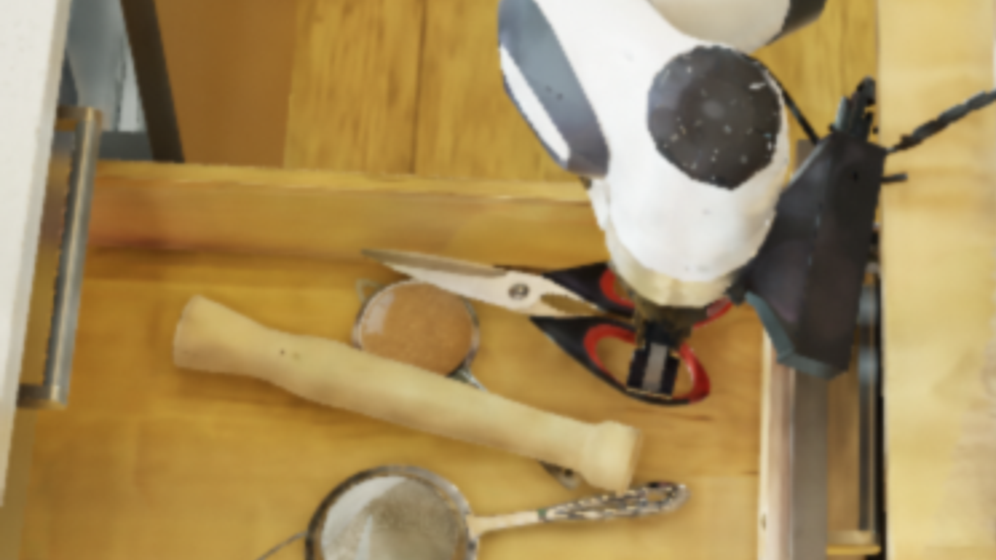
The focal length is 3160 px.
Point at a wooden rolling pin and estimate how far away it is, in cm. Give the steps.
Pixel: (306, 360)
Edge pixels: (177, 327), (634, 466)
Apparent size = √((634 − 177)² + (466 − 327)²) = 478 px
Actual size ≈ 27.8 cm
Depth = focal length × actual size ÷ apparent size = 3160 × 27.8 ÷ 478 = 183.8 cm
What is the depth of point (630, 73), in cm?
155.5
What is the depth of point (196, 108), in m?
1.932
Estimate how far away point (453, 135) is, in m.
2.637
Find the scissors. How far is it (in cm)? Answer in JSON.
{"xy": [585, 280], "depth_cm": 187.3}
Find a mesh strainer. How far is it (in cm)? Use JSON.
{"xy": [437, 529], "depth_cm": 180.3}
